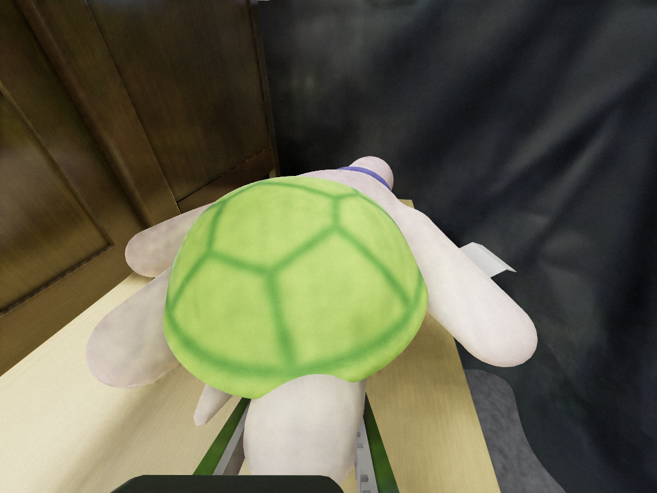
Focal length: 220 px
Measured from the camera, the spot at pixel (14, 13) is 14 centimeters away.
Checking the spot at pixel (335, 330) against the spot at pixel (64, 97), the farther from the camera turns out to be the spot at pixel (64, 97).
Depth-wise, of the spot at pixel (57, 443) and the spot at pixel (127, 364), the nearer is the spot at pixel (127, 364).
The spot at pixel (127, 364) lies at a distance from the spot at pixel (64, 97) of about 20 centimeters.
Relative to the camera, the spot at pixel (11, 314) sits at a depth of 15 centimeters.
Going straight from the spot at pixel (11, 314) to the spot at pixel (15, 160) covers 10 centimeters.
The spot at pixel (15, 160) lies at roughly 14 centimeters from the camera.
